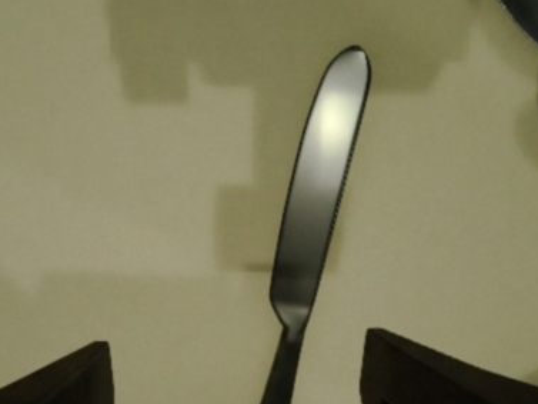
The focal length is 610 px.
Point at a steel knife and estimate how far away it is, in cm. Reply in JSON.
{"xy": [293, 286], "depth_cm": 24.0}
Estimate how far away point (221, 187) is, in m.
0.220
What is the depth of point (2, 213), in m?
0.226
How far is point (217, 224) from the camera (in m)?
0.229
